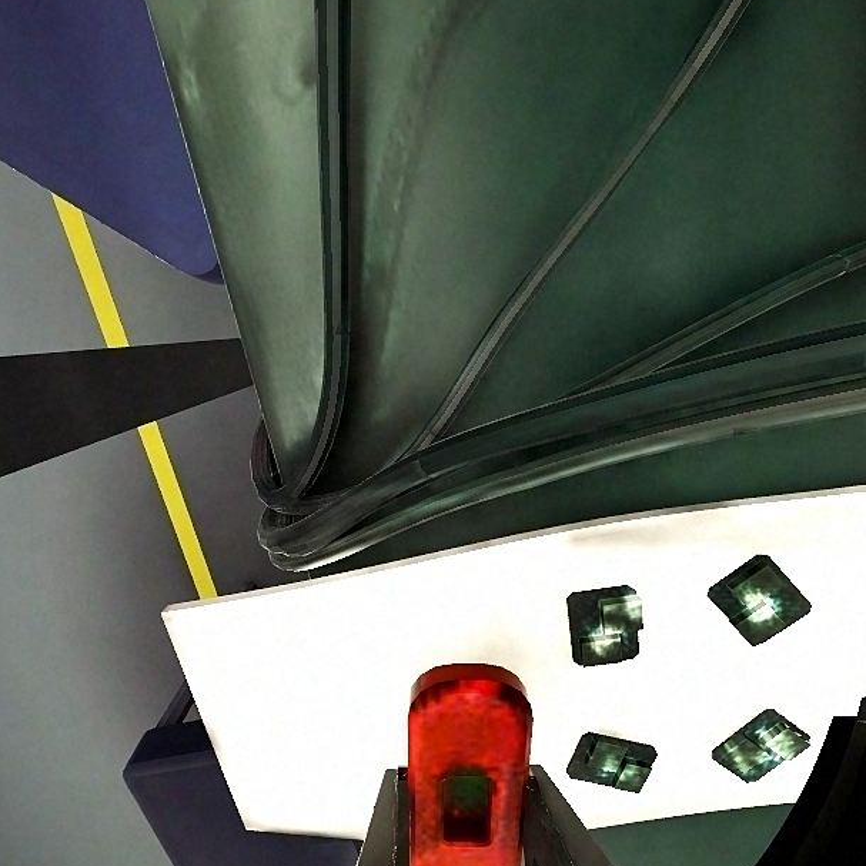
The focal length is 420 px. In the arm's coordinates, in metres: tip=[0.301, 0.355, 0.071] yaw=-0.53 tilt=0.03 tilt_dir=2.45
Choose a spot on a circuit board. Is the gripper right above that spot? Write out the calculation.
Circuit board: pixel (602, 751)
Spot straight below the gripper: (456, 712)
Error right in the image ≈ 0.037 m
Error up in the image ≈ -0.007 m
Image right, in the arm's axes = (cos(yaw), sin(yaw)) = (cos(-0.53), sin(-0.53)) = (0.863, -0.506)
Image up, in the arm's axes = (-sin(yaw), cos(yaw)) = (0.506, 0.863)
Move = error right · image right + error up · image up = 0.037 · (0.863, -0.506) + (-0.007) · (0.506, 0.863) = (0.028, -0.025) m
New position = tip + move = (0.301, 0.355) + (0.028, -0.025) = (0.329, 0.330) m
Distance to move = √(0.028² + (-0.025)²) = 0.038 m
Lined up (within 0.02 m)? 0.038 ≥ 0.02, so no
